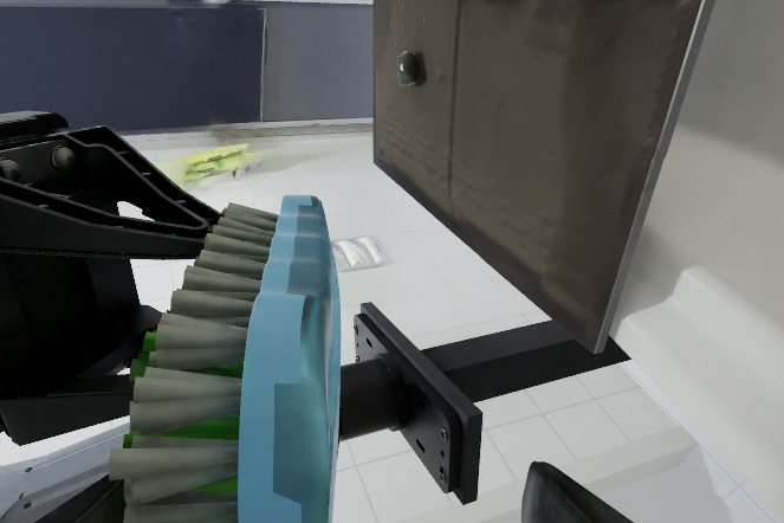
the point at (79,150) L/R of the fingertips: left
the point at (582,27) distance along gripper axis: 5.6 in
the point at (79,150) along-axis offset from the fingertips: 3.8 in
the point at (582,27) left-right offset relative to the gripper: 3.7 in to the right
